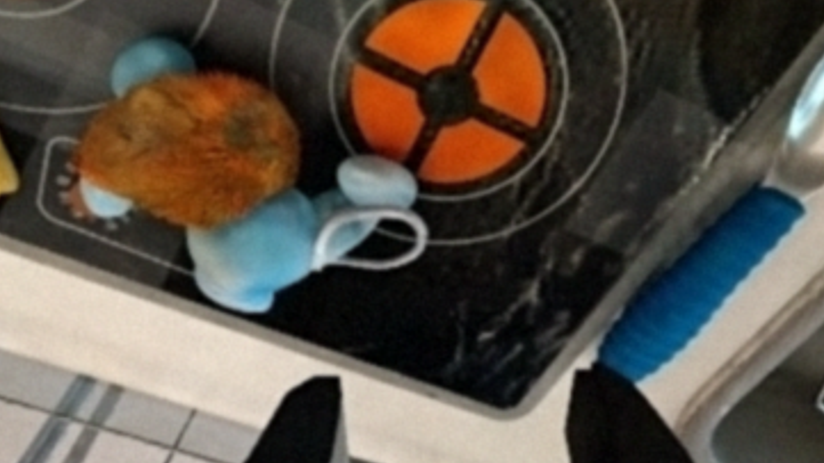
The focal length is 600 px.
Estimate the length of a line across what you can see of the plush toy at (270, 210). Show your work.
Actual span ≈ 7.6 cm
Edges: (102, 112), (364, 266)
Span in pixels = √((364 - 102)² + (266 - 112)²) = 304 px
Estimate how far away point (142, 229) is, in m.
0.178
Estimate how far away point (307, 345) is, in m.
0.201
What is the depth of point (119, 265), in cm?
18.5
